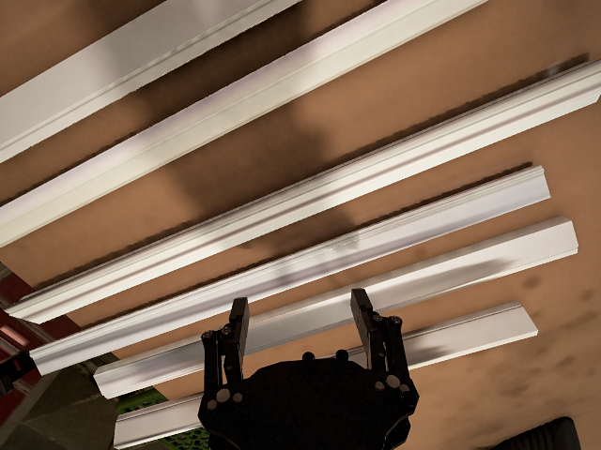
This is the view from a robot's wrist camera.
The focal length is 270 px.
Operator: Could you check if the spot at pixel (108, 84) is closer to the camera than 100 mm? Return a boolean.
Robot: false
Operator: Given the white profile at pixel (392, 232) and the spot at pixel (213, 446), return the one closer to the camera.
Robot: the spot at pixel (213, 446)
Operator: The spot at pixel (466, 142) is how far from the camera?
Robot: roughly 194 mm
